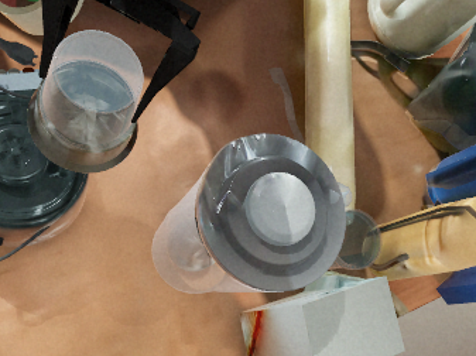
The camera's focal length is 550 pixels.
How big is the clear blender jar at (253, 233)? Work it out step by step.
Real span ≈ 18.2 cm
Endpoints: (206, 292), (318, 155)
Apparent span = √((318 − 206)² + (292 − 155)²) = 177 px
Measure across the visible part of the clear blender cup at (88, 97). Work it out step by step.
Real span ≈ 10.1 cm
Endpoints: (77, 148), (104, 32)
Apparent span = √((104 − 77)² + (148 − 32)²) = 119 px
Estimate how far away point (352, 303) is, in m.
0.580
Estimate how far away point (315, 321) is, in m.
0.559
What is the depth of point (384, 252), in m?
0.749
